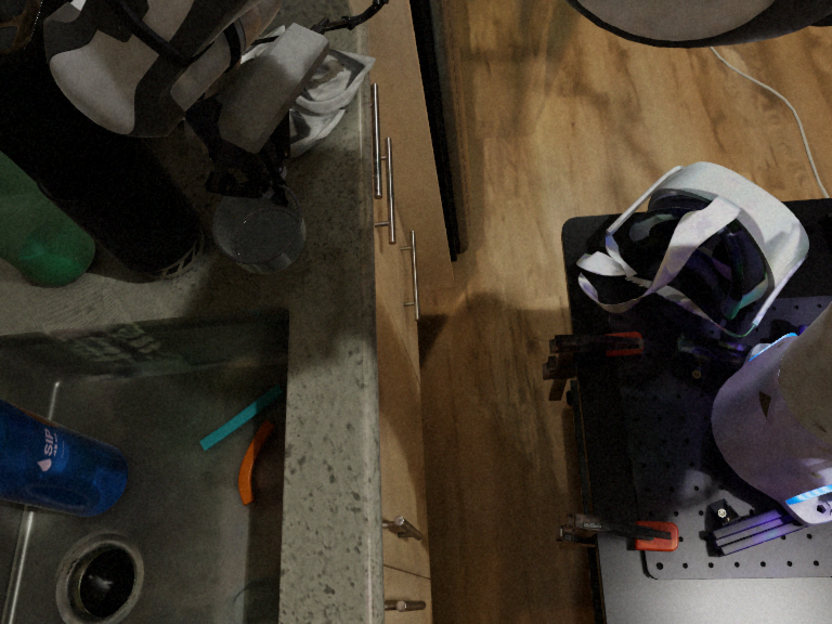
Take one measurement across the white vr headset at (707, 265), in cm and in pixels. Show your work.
Real size ≈ 19.6 cm
Edges: (627, 208), (767, 309)
Apparent size = √((767 − 627)² + (309 − 208)²) = 173 px
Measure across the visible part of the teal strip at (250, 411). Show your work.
Real size ≈ 12.2 cm
Edges: (202, 446), (281, 389)
Apparent size = √((281 − 202)² + (446 − 389)²) = 97 px
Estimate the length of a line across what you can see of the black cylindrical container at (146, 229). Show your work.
Real size ≈ 10.5 cm
Edges: (90, 237), (159, 160)
Apparent size = √((159 − 90)² + (237 − 160)²) = 103 px
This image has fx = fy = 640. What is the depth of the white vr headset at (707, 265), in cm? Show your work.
Depth = focal length × real size / apparent size = 640 × 19.6 / 173 = 72.5 cm
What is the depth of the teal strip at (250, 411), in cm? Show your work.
Depth = focal length × real size / apparent size = 640 × 12.2 / 97 = 80.5 cm
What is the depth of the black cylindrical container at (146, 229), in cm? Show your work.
Depth = focal length × real size / apparent size = 640 × 10.5 / 103 = 65.2 cm
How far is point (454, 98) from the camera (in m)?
1.171
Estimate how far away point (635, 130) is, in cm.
181.6
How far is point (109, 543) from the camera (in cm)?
79.3
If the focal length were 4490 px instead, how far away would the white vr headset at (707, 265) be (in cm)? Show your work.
Depth = focal length × real size / apparent size = 4490 × 19.6 / 173 = 508.7 cm
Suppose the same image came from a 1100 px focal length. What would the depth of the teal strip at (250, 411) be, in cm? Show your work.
Depth = focal length × real size / apparent size = 1100 × 12.2 / 97 = 138.4 cm
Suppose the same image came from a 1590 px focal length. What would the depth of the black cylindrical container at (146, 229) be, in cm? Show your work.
Depth = focal length × real size / apparent size = 1590 × 10.5 / 103 = 162.1 cm
